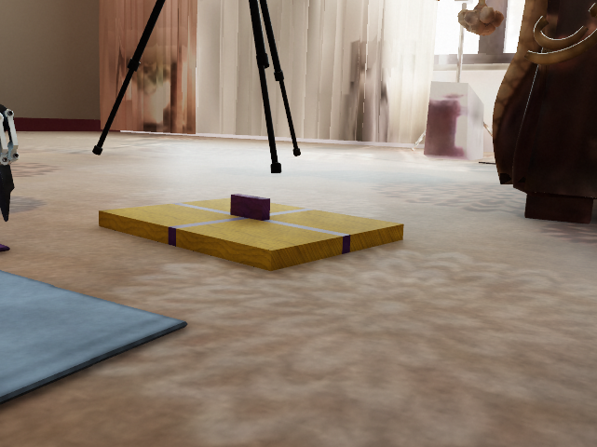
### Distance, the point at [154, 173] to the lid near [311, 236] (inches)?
The point at [154, 173] and the lid near [311, 236] are 36.3 inches apart.

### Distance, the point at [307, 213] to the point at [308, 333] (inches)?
The point at [307, 213] and the point at [308, 333] are 15.5 inches apart.

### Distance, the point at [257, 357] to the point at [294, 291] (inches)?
The point at [257, 357] and the point at [294, 291] are 5.6 inches apart.

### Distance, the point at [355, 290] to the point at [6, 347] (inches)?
The point at [355, 290] and the point at [6, 347] are 10.7 inches apart.

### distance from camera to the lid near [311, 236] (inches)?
The depth at the lid near [311, 236] is 24.9 inches.

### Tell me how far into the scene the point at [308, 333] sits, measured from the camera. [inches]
The camera is separated from the point at [308, 333] by 15.7 inches.

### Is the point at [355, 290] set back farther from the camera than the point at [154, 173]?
no

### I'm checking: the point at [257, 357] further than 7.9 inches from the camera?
yes

